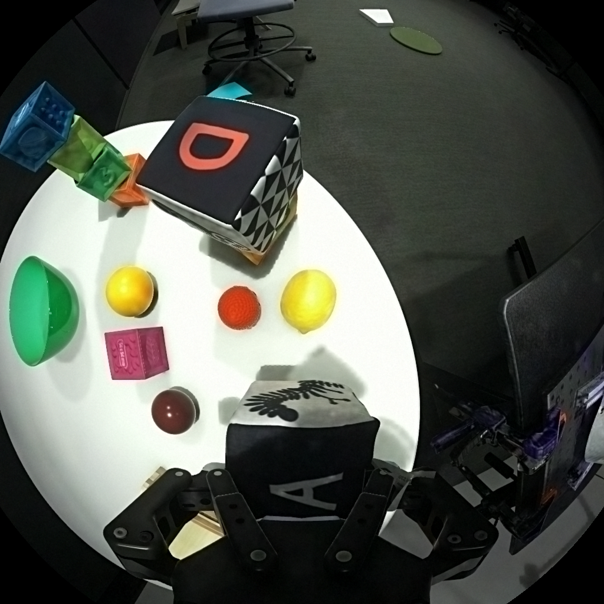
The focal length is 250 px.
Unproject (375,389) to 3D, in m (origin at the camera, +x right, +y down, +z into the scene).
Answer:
(0.083, 0.099, 0.265)

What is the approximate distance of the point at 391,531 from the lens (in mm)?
773

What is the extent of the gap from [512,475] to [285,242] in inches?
23.38

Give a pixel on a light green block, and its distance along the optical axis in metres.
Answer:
[78, 155], 0.151 metres

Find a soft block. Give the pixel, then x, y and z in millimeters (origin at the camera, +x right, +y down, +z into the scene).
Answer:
[236,163], at (-34, -72, 114)

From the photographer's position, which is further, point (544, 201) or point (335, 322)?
point (544, 201)

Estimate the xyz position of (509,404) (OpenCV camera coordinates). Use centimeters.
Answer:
(30.8, 15.2, 26.1)

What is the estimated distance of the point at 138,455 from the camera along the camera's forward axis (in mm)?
265

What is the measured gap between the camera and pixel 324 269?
0.272 meters

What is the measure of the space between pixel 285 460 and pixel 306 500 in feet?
0.092

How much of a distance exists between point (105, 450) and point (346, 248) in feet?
1.551

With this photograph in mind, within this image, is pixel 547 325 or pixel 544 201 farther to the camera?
pixel 544 201

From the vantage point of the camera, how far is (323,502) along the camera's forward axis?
10.0cm

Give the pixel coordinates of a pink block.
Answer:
(130,363)

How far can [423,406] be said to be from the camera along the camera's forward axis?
0.870 meters

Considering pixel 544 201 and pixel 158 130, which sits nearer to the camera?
pixel 158 130

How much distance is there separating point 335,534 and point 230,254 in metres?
0.269

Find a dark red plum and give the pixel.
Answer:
(178, 416)

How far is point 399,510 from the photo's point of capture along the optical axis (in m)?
0.906

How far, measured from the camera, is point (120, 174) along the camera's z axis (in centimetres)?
21.7

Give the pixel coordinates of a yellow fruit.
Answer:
(120, 291)

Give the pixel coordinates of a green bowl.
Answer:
[36, 296]

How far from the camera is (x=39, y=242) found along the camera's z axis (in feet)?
0.937
